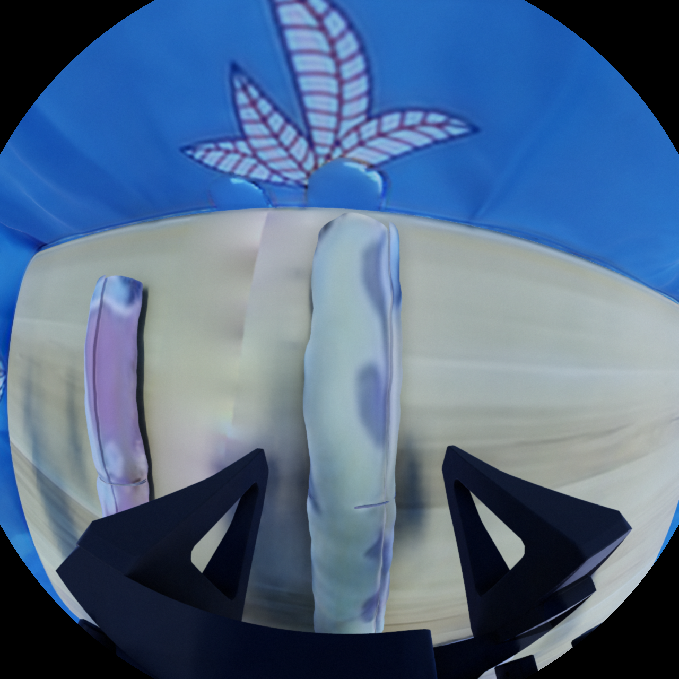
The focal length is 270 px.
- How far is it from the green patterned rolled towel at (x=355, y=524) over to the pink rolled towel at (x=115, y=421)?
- 0.149 m.
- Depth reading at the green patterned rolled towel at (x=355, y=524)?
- 0.099 m.
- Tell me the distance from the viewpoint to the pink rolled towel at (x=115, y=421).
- 0.117 m.
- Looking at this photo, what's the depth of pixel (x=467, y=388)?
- 0.143 m.
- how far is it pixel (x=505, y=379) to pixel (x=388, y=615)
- 0.193 m.
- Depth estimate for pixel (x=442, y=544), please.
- 0.128 m.
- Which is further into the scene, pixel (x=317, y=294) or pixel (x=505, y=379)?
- Pixel (x=505, y=379).
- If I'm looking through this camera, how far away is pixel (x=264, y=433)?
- 0.142 m.
